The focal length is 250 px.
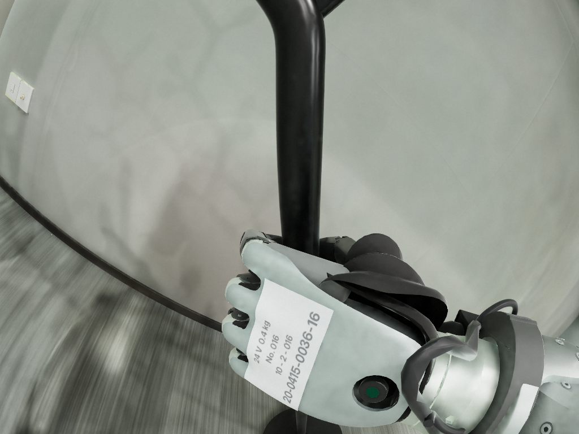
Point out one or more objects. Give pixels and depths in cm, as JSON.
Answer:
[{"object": "black clothes rack", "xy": [308, 25], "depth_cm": 7.9}]

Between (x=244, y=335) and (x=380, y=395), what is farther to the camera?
(x=244, y=335)

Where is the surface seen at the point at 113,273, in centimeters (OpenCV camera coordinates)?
(-63.9, 20.4, 74.8)

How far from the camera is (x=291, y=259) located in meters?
0.096

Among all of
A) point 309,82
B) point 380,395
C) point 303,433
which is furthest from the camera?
point 303,433

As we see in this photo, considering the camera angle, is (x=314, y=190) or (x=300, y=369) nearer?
(x=300, y=369)

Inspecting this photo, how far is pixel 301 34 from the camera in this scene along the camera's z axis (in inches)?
3.20

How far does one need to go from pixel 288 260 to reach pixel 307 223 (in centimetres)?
3.8

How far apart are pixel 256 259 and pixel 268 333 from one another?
1.21 inches

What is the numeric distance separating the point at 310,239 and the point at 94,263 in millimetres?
945

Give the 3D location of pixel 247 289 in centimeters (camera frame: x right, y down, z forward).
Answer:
(-1.7, 3.0, 10.3)

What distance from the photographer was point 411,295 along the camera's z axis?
0.323 feet

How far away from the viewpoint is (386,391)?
6.6 centimetres

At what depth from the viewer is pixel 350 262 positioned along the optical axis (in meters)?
0.090

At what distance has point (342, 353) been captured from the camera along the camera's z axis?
76 millimetres

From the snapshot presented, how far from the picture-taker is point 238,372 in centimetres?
10.7

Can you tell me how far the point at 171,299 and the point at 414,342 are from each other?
0.932 metres

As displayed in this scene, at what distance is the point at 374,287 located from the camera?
0.076 meters
